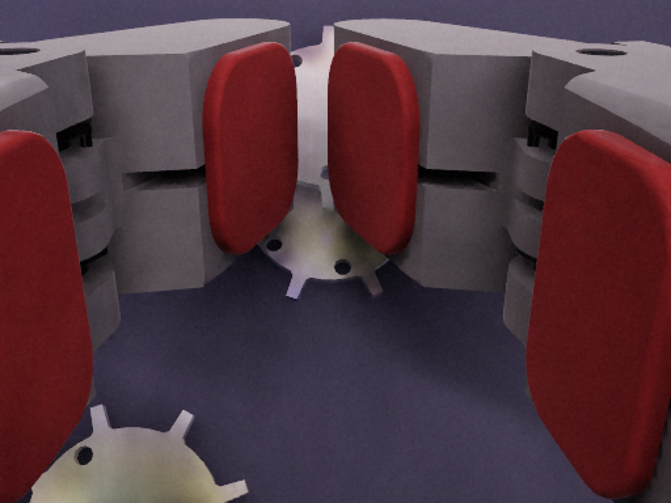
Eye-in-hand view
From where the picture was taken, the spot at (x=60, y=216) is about 68 mm away.
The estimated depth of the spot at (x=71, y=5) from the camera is 169 mm.
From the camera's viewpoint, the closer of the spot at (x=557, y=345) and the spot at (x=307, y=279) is the spot at (x=557, y=345).
